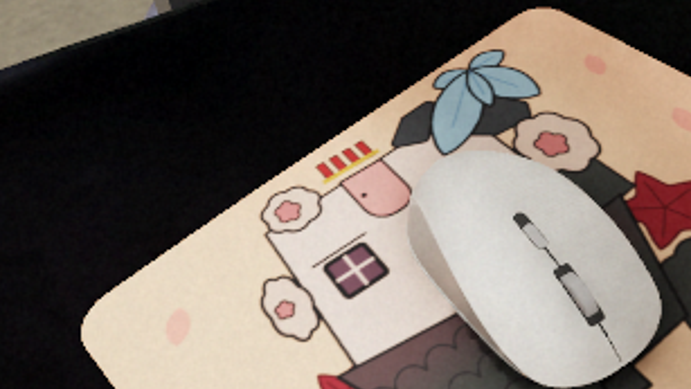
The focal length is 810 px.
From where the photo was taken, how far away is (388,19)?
0.409 metres

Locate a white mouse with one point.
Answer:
(507, 261)

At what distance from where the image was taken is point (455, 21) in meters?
0.401

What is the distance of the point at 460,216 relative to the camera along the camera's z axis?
11.01 inches

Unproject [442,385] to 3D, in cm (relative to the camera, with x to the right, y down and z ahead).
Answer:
(3.2, 6.1, 27.3)

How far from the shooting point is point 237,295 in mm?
308

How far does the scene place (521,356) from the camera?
0.855ft

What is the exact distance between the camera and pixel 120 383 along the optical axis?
0.954 ft

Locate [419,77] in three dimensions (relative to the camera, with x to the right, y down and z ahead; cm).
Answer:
(3.5, -5.6, 37.7)

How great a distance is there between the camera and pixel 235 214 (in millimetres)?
333

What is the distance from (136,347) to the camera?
0.299m
